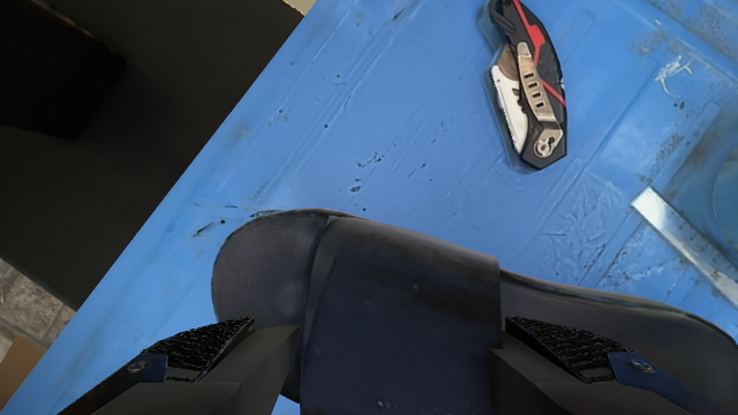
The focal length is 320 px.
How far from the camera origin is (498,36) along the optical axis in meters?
0.210

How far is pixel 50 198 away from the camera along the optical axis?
0.467 m

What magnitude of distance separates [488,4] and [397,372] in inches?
8.89

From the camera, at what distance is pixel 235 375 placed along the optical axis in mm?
85

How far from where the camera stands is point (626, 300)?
0.539 feet

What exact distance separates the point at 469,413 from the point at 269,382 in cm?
6.8

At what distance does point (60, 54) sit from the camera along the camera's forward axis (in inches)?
15.12

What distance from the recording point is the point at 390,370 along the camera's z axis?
0.391 ft

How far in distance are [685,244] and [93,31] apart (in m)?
0.727

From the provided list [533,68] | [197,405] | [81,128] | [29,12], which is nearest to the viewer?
[197,405]

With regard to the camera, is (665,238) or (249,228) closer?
(249,228)

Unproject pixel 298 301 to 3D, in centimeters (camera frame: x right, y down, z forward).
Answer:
(-3.8, 5.1, 17.1)

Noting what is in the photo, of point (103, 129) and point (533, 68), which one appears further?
point (103, 129)

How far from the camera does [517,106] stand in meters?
0.207

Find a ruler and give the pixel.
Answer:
(728,279)

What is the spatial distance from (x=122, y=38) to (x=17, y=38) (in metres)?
0.145

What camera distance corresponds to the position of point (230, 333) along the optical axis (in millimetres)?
114

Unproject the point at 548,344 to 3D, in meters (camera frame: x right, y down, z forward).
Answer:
(0.058, 0.044, 0.103)
